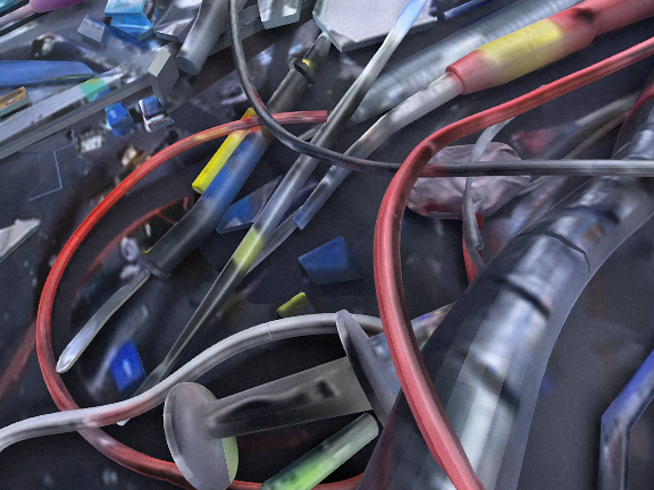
Behind the grey flanged cylinder near (x=377, y=386), at a greater camera distance, sits point (x=232, y=41), by 2 inches.
Behind point (x=401, y=441), at a greater camera distance, sits point (x=234, y=141), by 3 inches.
The distance between the lens and point (x=3, y=382) is 5 inches.
Of point (x=18, y=104) and point (x=438, y=155), the one nearer the lens is point (x=438, y=155).
From where the picture was taken, point (x=330, y=383) is about 4 inches away.
